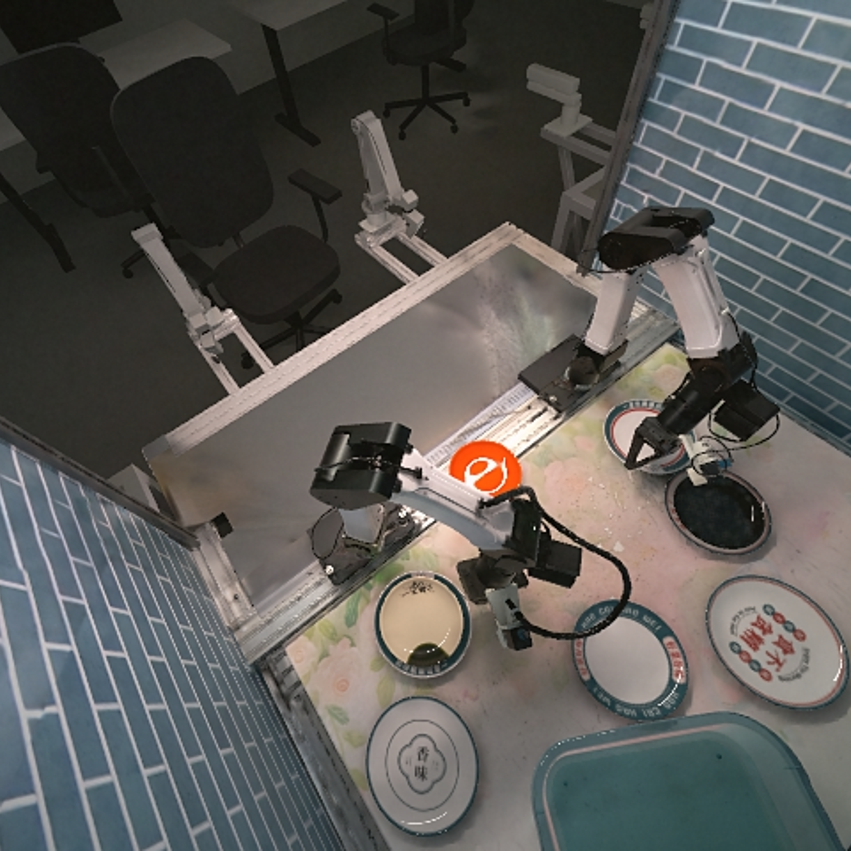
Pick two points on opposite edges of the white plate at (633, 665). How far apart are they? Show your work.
Physical size ≈ 17.7 cm
Edges: (592, 696), (677, 638)
Apparent size = √((677 − 592)² + (696 − 638)²) = 103 px
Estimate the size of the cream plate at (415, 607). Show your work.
Physical size ≈ 15.1 cm
Edges: (379, 621), (462, 621)
Apparent size = 462 − 379 = 83 px
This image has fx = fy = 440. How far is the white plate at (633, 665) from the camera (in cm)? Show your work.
Depth = focal length × physical size / apparent size = 440 × 17.7 / 103 = 75.6 cm
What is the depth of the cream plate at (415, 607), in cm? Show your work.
Depth = focal length × physical size / apparent size = 440 × 15.1 / 83 = 80.0 cm
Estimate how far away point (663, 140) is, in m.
0.889
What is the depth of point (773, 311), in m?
0.896
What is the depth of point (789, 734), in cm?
68.1
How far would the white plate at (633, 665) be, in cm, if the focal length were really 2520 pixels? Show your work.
Depth = focal length × physical size / apparent size = 2520 × 17.7 / 103 = 433.0 cm
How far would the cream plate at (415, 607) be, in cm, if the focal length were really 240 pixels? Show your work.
Depth = focal length × physical size / apparent size = 240 × 15.1 / 83 = 43.7 cm
